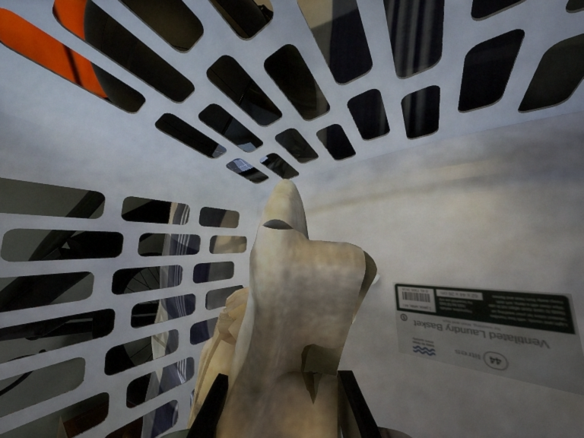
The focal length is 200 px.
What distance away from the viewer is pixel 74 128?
0.476 feet

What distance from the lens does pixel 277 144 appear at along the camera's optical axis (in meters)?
0.186

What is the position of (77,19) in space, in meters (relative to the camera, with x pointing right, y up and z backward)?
(-0.490, 0.455, -0.464)

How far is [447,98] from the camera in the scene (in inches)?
5.30

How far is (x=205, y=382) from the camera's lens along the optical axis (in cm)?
9.2

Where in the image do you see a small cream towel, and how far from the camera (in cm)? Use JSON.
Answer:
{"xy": [267, 366], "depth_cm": 6.8}

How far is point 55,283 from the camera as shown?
596mm

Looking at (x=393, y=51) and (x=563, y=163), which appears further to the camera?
(x=393, y=51)

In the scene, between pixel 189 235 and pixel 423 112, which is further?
pixel 189 235

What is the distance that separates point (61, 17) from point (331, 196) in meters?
0.716

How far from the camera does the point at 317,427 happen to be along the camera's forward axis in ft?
0.243

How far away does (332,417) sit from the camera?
3.08 inches

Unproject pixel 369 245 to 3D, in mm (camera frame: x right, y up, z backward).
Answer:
(78, -27, -206)

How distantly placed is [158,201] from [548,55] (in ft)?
3.303

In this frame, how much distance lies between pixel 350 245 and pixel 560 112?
0.605 ft

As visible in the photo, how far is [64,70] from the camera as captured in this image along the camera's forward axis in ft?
1.497

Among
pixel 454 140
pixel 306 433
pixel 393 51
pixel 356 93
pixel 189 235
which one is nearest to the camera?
pixel 306 433

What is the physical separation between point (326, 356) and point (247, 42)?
0.156 meters

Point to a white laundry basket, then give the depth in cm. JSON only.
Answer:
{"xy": [453, 220], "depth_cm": 17.1}
